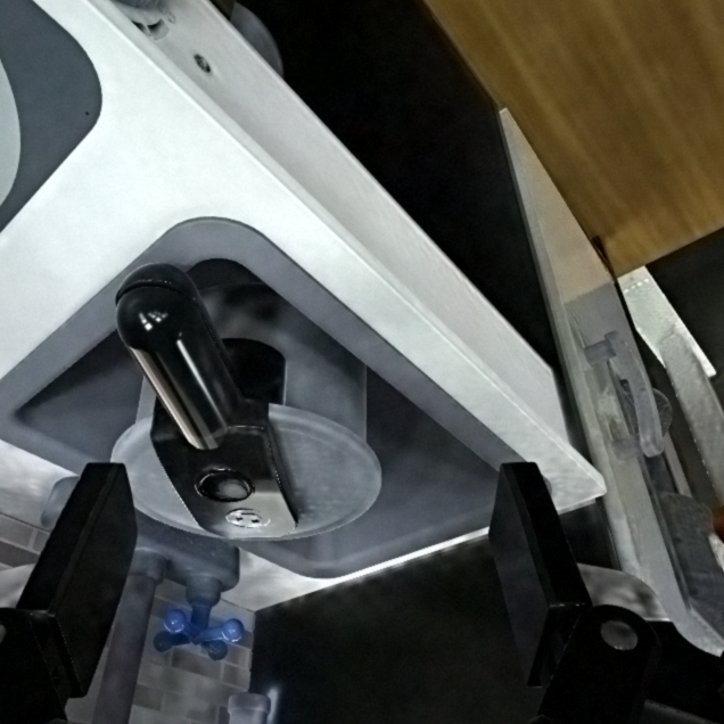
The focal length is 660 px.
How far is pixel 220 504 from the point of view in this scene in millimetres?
293

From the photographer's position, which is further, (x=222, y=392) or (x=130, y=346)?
(x=222, y=392)

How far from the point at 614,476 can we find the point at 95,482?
336 mm

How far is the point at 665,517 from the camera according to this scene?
0.448m

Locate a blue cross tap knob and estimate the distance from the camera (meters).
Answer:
[178, 622], 0.350 meters

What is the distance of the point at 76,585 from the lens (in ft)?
0.334

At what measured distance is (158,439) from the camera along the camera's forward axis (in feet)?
0.871

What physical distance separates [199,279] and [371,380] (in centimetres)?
12.1

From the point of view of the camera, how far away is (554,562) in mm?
107

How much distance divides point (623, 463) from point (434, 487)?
12.4 centimetres

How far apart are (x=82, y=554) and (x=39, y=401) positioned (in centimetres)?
24.6

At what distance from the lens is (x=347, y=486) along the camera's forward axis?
311mm

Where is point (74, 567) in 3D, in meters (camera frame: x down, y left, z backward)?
(0.034, 0.047, -0.102)

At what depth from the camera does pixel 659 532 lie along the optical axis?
0.432 meters

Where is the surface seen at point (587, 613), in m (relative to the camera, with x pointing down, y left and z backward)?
(0.037, -0.033, -0.095)

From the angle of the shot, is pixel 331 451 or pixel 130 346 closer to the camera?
pixel 130 346

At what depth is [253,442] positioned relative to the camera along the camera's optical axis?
0.263m

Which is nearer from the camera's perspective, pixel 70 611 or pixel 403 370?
pixel 70 611
